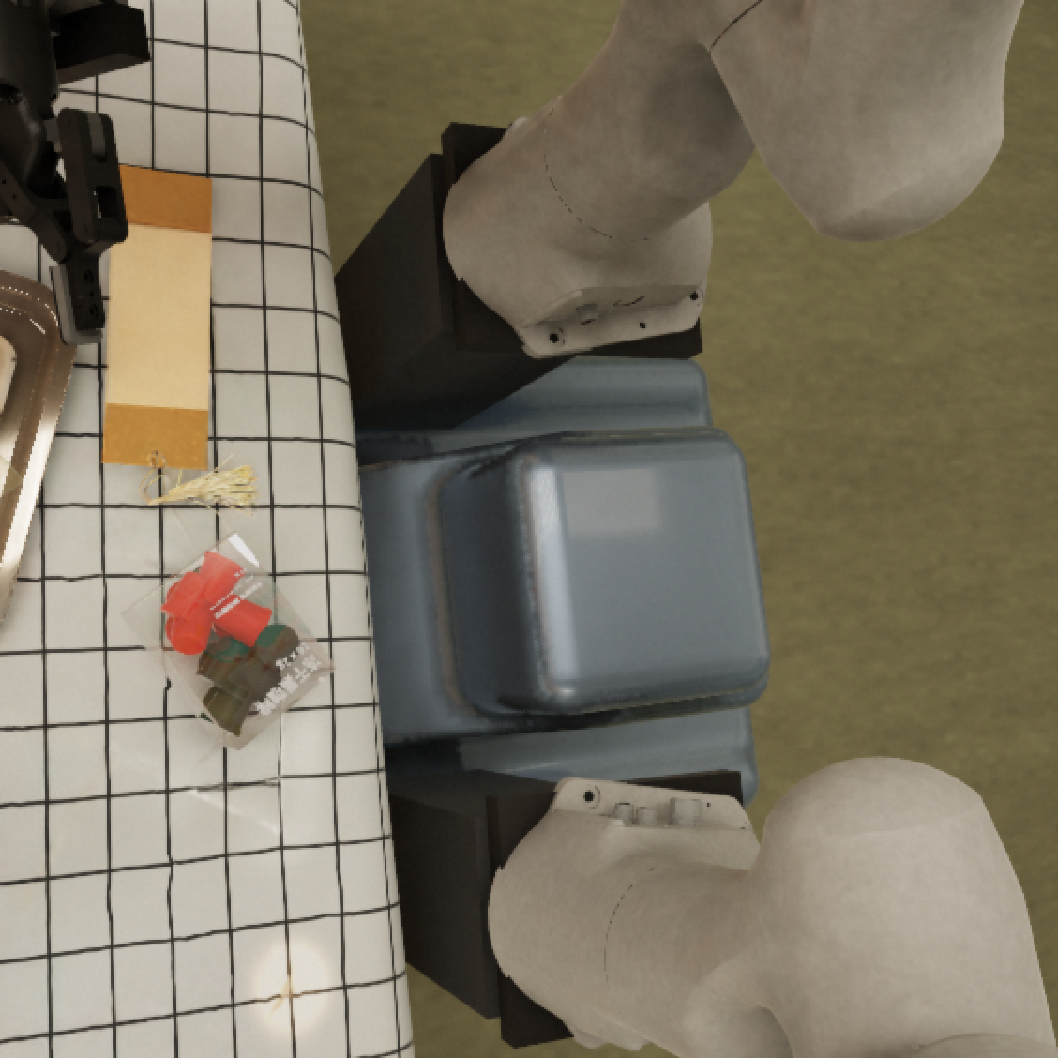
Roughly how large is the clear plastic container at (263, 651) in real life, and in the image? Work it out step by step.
Physical span ≈ 10.8 cm
Edge pixels: (177, 572), (283, 713)
Span in pixels = √((283 − 177)² + (713 − 572)²) = 176 px
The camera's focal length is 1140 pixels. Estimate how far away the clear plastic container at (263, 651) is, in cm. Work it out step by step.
Distance from the camera = focal length × physical span / span in pixels = 1140 × 10.8 / 176 = 70.0 cm
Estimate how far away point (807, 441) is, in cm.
186.1
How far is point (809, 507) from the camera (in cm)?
184.6
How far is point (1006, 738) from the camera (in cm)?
192.6
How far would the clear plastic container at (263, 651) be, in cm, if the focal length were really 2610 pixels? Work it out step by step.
Distance from the camera = focal length × physical span / span in pixels = 2610 × 10.8 / 176 = 160.2 cm
